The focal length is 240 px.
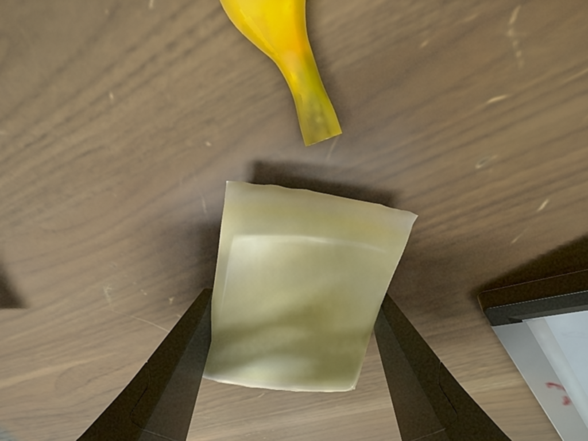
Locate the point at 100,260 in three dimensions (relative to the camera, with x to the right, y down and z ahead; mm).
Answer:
(-111, 23, 138)

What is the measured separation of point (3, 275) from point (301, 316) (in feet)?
0.618

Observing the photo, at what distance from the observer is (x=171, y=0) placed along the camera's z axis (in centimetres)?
9.1

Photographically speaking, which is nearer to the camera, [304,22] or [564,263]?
[304,22]

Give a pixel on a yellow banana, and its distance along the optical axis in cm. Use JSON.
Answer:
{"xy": [282, 24], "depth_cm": 7.3}

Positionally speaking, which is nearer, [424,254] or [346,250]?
[346,250]

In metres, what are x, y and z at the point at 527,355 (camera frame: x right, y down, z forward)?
(0.117, 0.068, 0.121)

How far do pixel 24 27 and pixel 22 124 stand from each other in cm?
4.0

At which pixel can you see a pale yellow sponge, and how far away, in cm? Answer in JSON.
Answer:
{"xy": [279, 271], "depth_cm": 9.6}

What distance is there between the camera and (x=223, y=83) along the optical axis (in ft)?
0.327

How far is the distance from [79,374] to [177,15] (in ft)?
0.788

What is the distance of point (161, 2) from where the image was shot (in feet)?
0.299

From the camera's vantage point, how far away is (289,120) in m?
0.103

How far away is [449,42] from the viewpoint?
0.089m

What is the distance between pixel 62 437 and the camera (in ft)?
0.703

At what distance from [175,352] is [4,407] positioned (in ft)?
0.857

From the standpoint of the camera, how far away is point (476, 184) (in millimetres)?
107

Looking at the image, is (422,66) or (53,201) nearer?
(422,66)

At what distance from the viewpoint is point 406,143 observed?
10.3 centimetres
